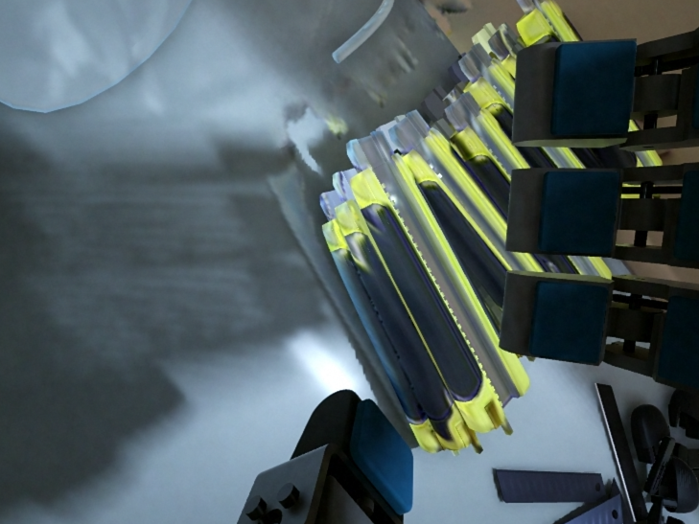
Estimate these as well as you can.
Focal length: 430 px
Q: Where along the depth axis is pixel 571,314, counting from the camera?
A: 12.2 cm
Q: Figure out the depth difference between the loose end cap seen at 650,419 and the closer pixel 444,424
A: 11.0 cm
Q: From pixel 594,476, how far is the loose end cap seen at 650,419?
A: 6.4 cm
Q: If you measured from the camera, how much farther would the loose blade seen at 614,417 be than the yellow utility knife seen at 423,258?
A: 11.3 cm
